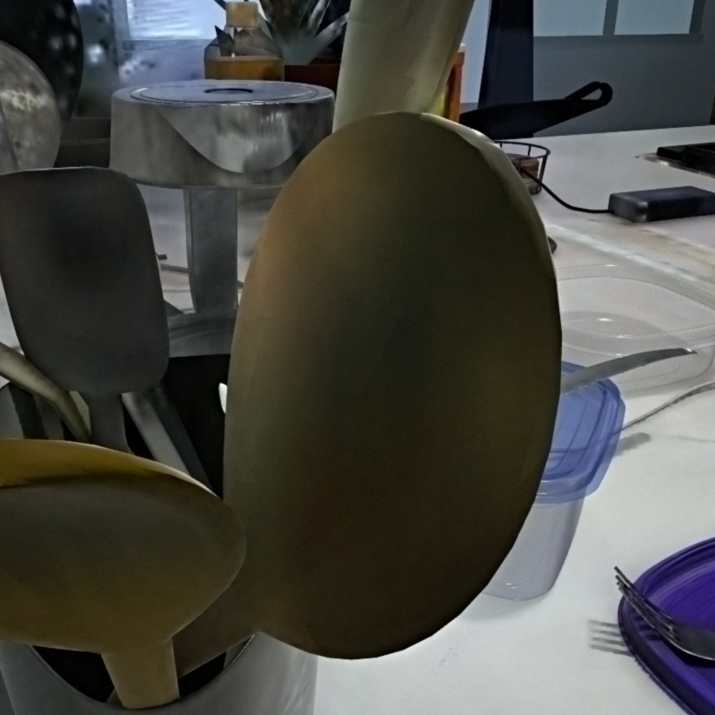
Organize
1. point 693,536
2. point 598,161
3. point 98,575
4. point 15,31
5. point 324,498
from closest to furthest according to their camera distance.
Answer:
point 98,575 → point 324,498 → point 15,31 → point 693,536 → point 598,161

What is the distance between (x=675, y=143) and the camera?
169.8 cm

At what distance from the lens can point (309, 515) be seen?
0.15 metres

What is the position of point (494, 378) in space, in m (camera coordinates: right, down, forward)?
(0.017, 0.003, 0.108)

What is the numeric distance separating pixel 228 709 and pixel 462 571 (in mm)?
124

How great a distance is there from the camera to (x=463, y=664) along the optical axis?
15.65 inches

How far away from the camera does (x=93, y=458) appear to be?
0.08m

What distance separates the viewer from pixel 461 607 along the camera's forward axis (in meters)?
0.12

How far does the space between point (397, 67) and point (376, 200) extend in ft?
0.09

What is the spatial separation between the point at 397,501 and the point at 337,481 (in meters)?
0.02

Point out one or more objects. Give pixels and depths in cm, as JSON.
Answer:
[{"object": "potted plant", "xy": [292, 6], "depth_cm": 130.4}, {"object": "fork", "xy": [683, 638], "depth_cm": 40.4}, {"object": "dark grey utensil", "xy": [86, 254], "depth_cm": 29.3}, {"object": "black power adapter", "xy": [673, 200], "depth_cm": 113.4}, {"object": "wooden spoon", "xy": [454, 282], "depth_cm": 11.3}]

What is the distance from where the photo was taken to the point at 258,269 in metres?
0.15

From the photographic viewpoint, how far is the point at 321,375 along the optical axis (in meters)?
0.14

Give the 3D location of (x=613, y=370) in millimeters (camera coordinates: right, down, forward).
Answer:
(153, 8, 509)

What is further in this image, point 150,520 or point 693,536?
point 693,536

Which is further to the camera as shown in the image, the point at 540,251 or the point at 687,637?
the point at 687,637

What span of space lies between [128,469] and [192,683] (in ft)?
0.75

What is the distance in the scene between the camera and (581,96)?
6.705ft
